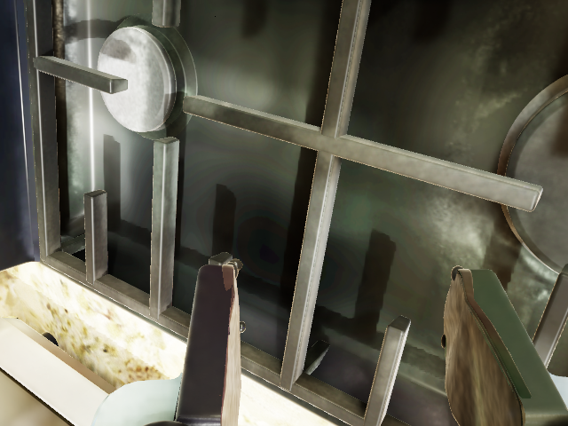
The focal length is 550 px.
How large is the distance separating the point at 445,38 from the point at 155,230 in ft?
0.580

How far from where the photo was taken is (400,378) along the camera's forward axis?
0.303 metres

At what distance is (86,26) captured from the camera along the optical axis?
353 mm

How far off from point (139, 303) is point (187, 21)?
6.64 inches

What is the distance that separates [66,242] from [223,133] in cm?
14.6

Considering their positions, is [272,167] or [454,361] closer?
[454,361]

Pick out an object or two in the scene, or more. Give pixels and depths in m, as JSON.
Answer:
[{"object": "stove", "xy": [357, 411], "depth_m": 0.273}, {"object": "burner cap", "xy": [142, 57], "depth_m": 0.321}]

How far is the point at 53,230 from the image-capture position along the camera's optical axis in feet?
1.208

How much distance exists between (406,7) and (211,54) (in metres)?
0.116

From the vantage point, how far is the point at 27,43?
34.3cm

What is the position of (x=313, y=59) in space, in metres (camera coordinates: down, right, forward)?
(-0.079, 0.015, 0.283)

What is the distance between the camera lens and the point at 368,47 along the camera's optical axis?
26.6 cm

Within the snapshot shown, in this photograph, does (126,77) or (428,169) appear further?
(126,77)

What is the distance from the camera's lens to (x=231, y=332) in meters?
0.096

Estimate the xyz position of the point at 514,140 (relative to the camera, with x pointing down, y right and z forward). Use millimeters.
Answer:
(-32, 100, 242)

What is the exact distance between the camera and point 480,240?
26.5 centimetres

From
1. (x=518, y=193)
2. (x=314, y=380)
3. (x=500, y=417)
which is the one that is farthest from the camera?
(x=314, y=380)

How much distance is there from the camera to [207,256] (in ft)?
1.194
